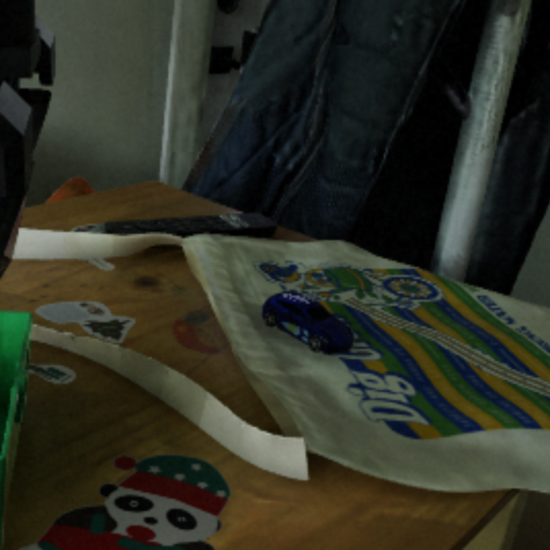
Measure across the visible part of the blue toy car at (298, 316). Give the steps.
Actual size ≈ 6.9 cm
Endpoints: (266, 298), (352, 347)
Apparent size = √((352 − 266)² + (347 − 298)²) = 99 px
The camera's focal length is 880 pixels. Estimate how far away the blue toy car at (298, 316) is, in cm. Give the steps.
Depth = focal length × actual size ÷ apparent size = 880 × 6.9 ÷ 99 = 61.3 cm
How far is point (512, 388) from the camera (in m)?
0.57
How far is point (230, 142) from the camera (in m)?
1.01
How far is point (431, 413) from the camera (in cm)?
53.7
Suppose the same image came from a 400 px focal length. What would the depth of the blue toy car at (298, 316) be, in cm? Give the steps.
Depth = focal length × actual size ÷ apparent size = 400 × 6.9 ÷ 99 = 27.9 cm
